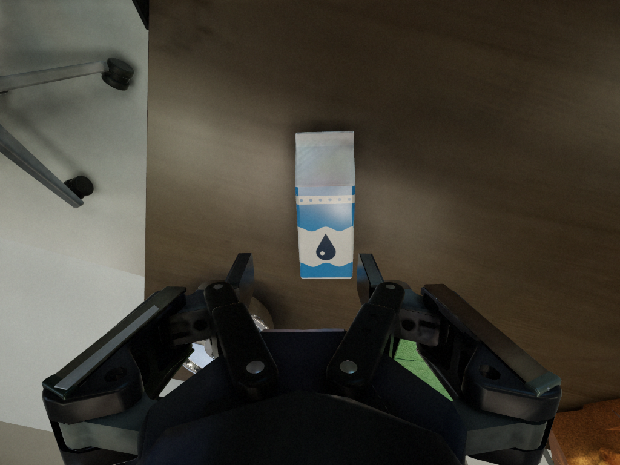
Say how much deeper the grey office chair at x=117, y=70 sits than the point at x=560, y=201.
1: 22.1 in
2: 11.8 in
1
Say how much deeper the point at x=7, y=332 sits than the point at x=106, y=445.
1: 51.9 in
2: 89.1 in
1
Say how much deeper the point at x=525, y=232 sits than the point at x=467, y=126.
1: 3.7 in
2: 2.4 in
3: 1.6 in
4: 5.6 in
3
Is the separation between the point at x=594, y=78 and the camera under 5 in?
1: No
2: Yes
1
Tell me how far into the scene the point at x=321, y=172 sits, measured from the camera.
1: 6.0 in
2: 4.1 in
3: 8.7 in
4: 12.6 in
3
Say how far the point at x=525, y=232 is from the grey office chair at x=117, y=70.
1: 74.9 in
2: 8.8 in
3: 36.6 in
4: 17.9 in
3
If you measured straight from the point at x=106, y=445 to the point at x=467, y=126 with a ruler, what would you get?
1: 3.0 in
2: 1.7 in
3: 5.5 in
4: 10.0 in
4
